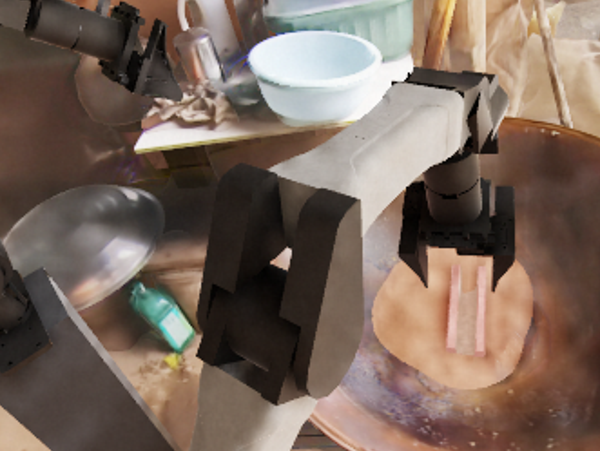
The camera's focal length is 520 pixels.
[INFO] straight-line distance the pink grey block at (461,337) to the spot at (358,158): 17 inches
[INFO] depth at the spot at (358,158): 13 inches
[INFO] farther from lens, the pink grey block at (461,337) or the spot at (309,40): the spot at (309,40)
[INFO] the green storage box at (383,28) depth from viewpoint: 42 inches
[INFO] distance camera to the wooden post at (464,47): 44 inches
